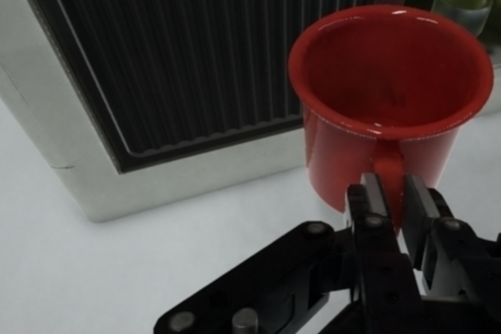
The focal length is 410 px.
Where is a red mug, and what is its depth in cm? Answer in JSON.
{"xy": [398, 87], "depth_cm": 24.1}
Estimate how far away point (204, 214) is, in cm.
31.7
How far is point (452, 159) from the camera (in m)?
0.362
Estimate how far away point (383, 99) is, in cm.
25.3
